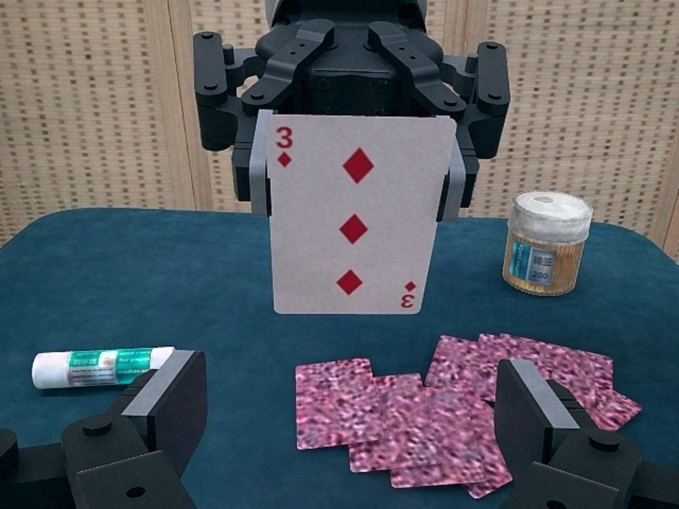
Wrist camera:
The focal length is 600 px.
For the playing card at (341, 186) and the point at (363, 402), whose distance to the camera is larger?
The farther one is the point at (363, 402).
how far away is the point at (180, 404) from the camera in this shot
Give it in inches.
I'd estimate 5.2 inches.
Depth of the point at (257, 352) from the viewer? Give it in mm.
I'd estimate 480 millimetres.
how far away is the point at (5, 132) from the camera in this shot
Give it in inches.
About 43.5 inches.
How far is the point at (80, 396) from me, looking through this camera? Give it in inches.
Around 17.0 inches.
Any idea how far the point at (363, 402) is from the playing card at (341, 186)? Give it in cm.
It comes to 26.0 centimetres.
